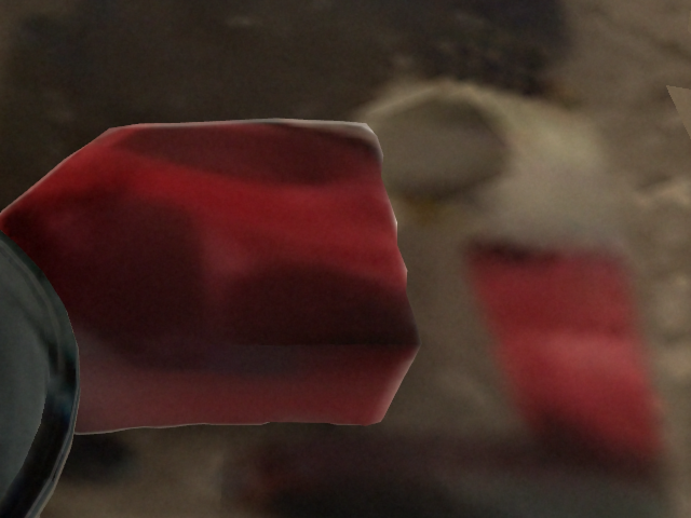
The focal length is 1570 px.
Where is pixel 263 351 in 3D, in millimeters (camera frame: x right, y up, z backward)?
(-17, -20, -334)

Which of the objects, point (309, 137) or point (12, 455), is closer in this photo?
point (12, 455)

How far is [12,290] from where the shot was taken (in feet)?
0.930

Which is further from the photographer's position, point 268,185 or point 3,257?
point 268,185

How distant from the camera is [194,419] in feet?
1.170

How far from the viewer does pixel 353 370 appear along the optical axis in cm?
33.9

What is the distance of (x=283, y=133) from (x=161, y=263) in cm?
5.5

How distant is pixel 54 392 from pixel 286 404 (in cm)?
9.8

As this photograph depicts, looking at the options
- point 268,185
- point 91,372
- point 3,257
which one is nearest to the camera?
point 3,257

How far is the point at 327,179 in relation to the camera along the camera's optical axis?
365 mm

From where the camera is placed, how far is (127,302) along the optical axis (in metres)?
0.334

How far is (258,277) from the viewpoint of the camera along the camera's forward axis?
340 mm

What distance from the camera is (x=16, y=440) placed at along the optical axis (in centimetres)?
30.6

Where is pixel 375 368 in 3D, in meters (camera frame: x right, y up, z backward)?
(0.006, -0.024, -0.339)

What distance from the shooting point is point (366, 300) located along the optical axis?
1.117 ft

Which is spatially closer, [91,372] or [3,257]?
[3,257]

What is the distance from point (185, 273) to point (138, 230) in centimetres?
1.4

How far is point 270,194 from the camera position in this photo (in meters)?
0.357

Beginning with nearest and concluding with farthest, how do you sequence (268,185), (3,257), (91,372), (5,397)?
1. (3,257)
2. (5,397)
3. (91,372)
4. (268,185)

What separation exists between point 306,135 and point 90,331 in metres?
0.078

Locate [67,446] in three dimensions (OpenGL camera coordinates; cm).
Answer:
(-4.5, -3.0, -25.5)

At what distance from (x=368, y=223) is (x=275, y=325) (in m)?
0.037
